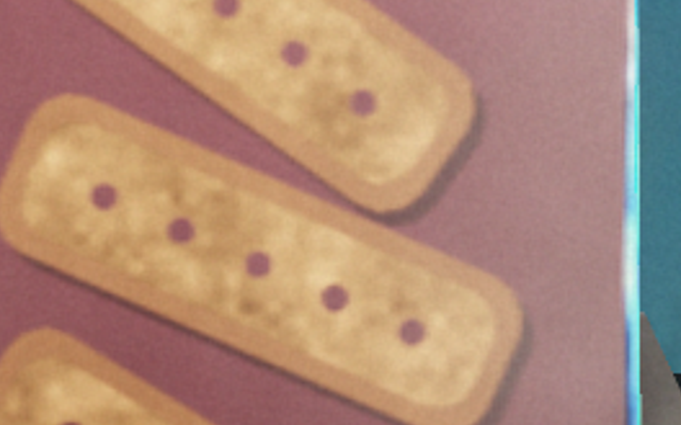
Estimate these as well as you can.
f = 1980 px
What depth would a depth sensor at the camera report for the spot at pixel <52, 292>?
around 12.9 cm

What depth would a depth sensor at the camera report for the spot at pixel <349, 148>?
around 12.9 cm

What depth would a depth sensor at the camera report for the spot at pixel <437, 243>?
around 13.0 cm

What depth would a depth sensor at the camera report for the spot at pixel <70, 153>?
around 12.9 cm

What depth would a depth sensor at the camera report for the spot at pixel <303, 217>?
around 12.9 cm

